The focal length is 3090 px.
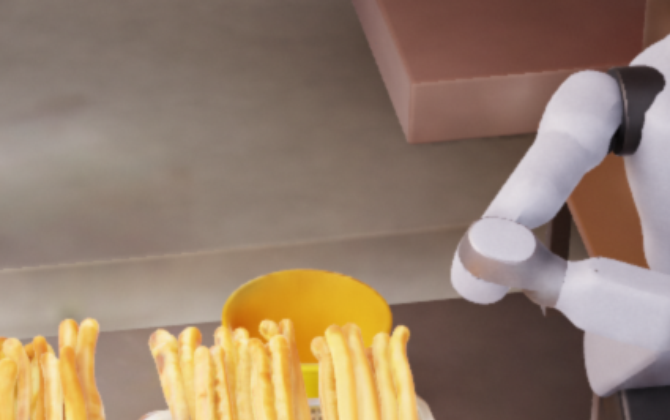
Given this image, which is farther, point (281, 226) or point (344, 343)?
point (281, 226)

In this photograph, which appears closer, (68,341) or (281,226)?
(68,341)

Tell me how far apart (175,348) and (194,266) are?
5.532ft

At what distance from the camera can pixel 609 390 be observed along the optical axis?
520.8 cm

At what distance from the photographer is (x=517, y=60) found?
6472mm

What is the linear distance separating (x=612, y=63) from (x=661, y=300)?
2108mm

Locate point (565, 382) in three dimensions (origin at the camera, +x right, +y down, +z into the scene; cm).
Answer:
(45.4, 34.0, 610.2)

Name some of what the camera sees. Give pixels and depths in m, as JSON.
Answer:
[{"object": "fried dough stick", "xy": [175, 367], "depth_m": 4.461}]

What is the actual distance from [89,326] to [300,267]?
1820 millimetres

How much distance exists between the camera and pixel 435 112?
6443 mm

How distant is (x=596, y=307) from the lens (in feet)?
14.512

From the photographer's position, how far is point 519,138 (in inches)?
256.71

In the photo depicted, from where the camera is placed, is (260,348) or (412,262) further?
(412,262)

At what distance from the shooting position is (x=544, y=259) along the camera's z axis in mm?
4415

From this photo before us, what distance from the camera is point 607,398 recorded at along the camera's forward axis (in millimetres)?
5273

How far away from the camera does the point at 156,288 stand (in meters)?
6.175

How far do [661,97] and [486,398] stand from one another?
1542 mm

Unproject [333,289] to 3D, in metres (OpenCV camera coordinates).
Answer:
(-0.003, 0.153, 5.954)
